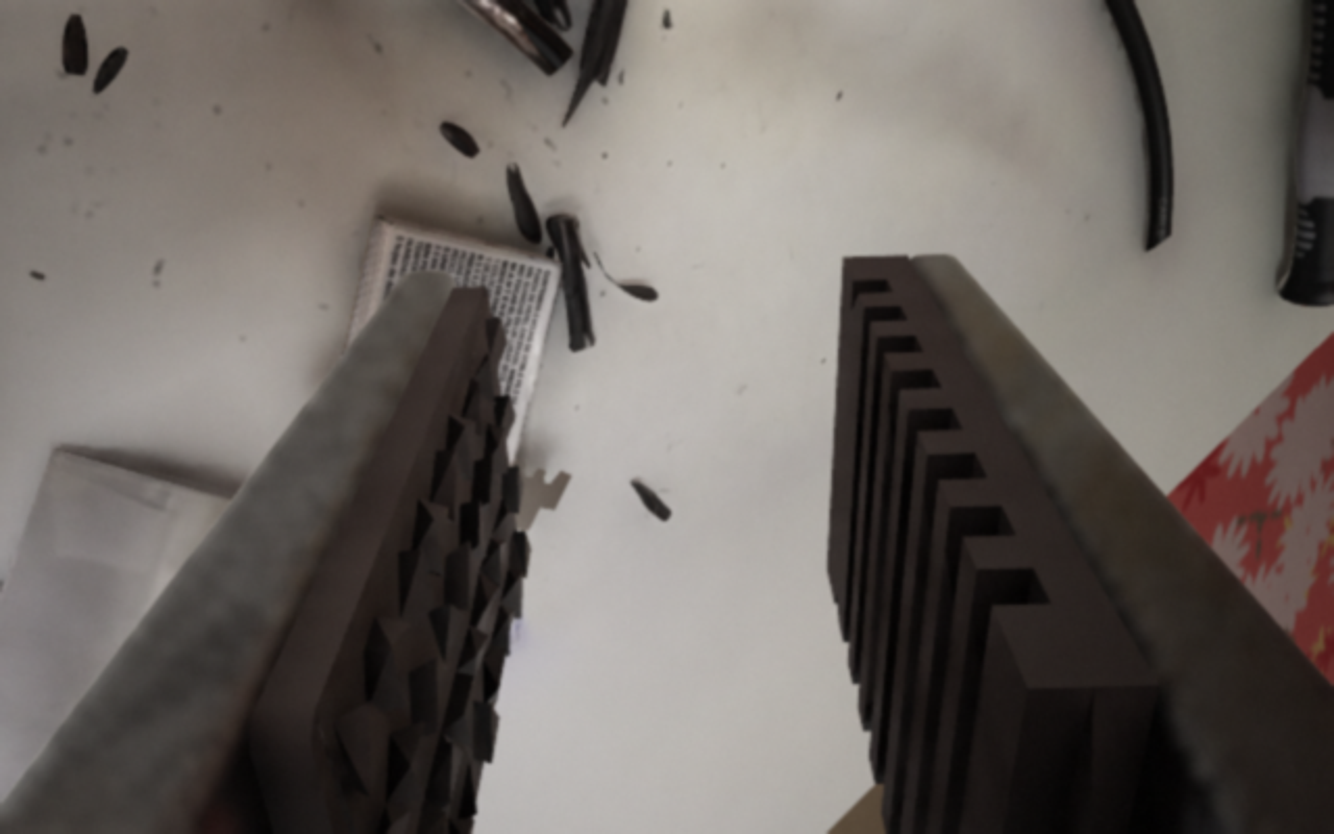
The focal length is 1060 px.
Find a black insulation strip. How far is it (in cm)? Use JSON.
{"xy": [570, 257], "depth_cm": 16.3}
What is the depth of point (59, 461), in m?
0.128
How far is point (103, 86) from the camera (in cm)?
12.1
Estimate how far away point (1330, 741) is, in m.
0.030
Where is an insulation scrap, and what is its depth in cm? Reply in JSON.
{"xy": [593, 67], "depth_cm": 15.5}
